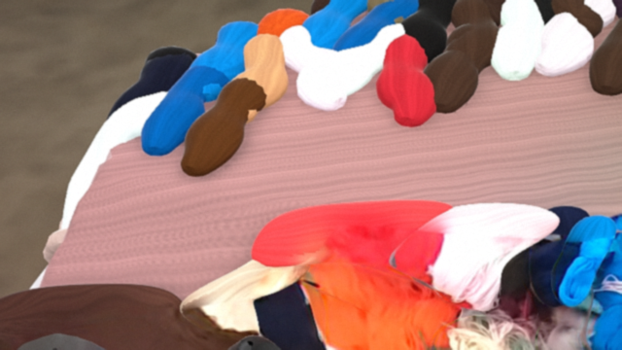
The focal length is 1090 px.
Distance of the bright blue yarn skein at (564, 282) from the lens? about 1.41 m
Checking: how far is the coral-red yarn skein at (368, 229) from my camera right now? about 1.48 m
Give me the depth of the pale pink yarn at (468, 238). about 1.44 m
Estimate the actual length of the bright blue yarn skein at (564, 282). about 0.13 m
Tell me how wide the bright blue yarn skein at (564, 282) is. about 0.06 m
